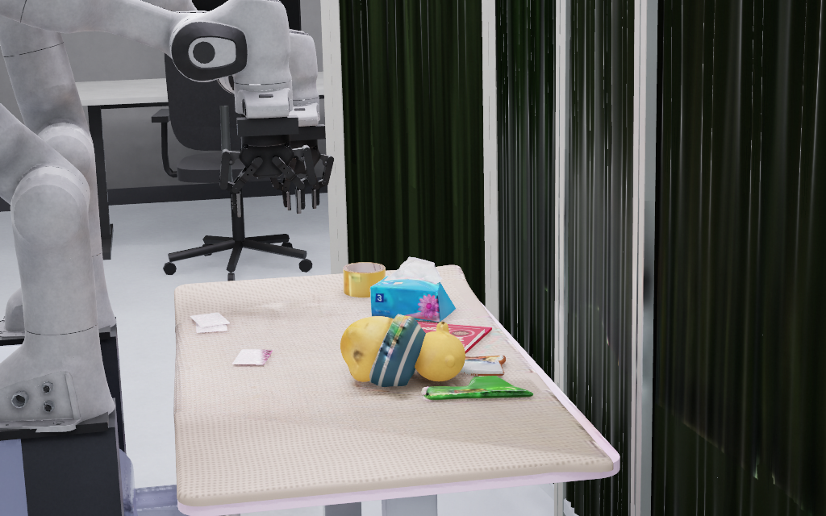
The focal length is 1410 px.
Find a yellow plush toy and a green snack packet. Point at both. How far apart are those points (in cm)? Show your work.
Yellow plush toy: at (410, 350), depth ≈ 227.5 cm
Green snack packet: at (476, 391), depth ≈ 223.3 cm
Offset across the image ≈ 12.2 cm
Depth offset = 227.5 - 223.3 = 4.2 cm
Total distance = √(offset across the image² + depth offset²) = √(12.2² + 4.2²) = 12.9 cm
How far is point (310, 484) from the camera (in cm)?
191.2
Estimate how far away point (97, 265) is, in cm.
263.0
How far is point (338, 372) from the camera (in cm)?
237.9
